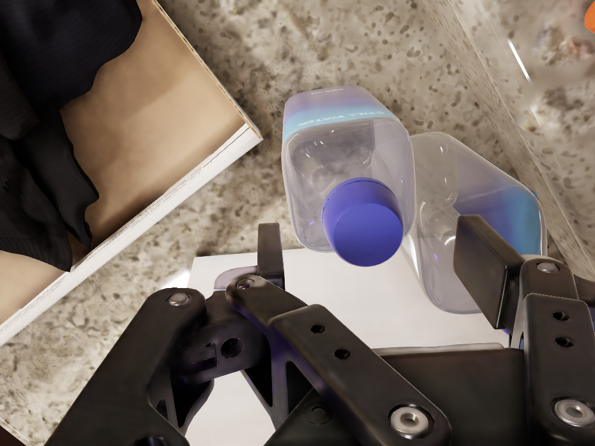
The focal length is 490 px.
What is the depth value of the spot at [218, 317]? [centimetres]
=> about 11.7 cm
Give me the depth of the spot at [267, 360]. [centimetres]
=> about 12.5 cm
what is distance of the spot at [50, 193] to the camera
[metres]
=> about 0.322 m
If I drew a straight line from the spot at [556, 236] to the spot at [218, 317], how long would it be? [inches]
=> about 13.1 in
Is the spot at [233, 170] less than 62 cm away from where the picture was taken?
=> yes
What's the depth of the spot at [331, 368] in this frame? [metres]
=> about 0.085 m
